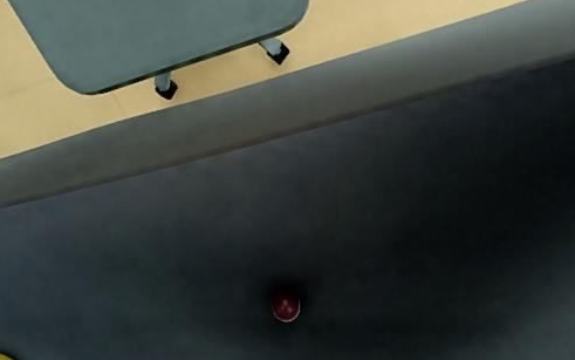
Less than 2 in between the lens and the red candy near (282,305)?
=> nope
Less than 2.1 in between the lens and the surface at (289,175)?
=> nope
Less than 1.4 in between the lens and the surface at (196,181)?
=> nope
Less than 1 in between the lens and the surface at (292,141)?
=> nope
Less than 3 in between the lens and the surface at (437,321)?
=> nope
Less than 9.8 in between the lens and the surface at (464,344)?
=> yep
